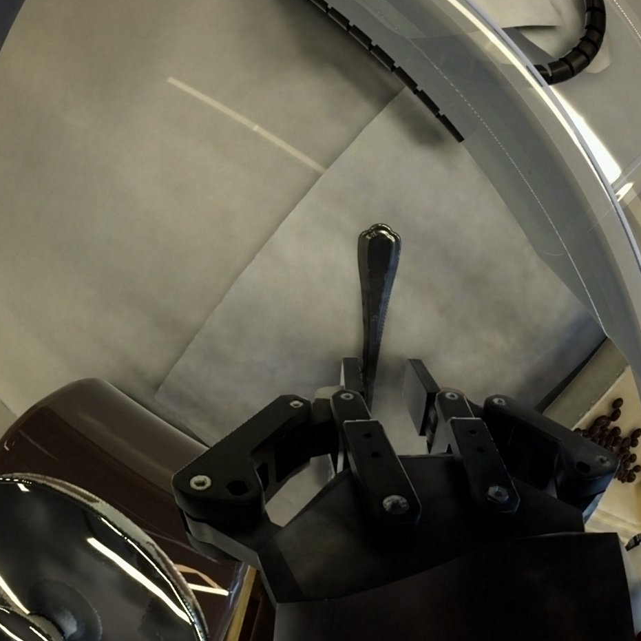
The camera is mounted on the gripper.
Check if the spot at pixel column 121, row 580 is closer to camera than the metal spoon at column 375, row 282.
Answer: yes
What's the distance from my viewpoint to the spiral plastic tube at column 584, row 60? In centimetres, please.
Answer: It's 8.7cm away.
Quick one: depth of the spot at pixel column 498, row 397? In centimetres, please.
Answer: Looks like 11.9cm.
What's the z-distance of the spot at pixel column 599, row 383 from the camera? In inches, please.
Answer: The spot at pixel column 599, row 383 sits about 5.4in away.
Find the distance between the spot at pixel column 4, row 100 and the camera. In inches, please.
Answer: It's roughly 5.3in from the lens.
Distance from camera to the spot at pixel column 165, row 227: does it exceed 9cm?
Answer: yes
